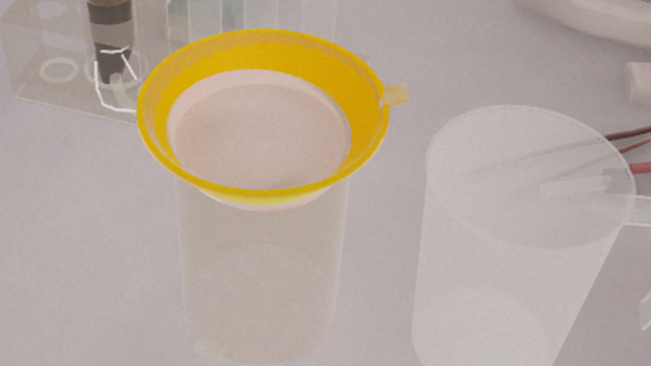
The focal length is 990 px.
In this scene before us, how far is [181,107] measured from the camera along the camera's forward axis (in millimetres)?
466

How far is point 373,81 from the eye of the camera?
18.18 inches

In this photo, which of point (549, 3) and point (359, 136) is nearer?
point (359, 136)

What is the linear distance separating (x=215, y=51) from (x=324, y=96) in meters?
0.057

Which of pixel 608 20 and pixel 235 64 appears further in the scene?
pixel 608 20

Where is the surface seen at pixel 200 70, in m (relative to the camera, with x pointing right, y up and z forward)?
(-0.060, 0.054, 0.476)

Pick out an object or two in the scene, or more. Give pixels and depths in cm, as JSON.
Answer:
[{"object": "clear container", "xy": [485, 289], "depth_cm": 44.2}, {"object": "clear test tube rack", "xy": [83, 93], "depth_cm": 63.8}]

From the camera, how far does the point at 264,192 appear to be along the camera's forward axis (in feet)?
1.334

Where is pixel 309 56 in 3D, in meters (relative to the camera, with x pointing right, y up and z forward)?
(-0.008, 0.062, 0.483)

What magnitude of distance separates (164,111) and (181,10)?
0.254 meters

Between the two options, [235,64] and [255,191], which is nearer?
[255,191]

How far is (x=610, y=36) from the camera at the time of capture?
0.738 metres

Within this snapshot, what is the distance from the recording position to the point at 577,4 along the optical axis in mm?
736

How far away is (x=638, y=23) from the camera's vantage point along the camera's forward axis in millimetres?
723

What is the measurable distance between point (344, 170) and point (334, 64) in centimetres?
7.9

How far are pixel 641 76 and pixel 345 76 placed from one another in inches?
11.88

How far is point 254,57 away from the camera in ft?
1.593

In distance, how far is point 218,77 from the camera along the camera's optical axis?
1.573ft
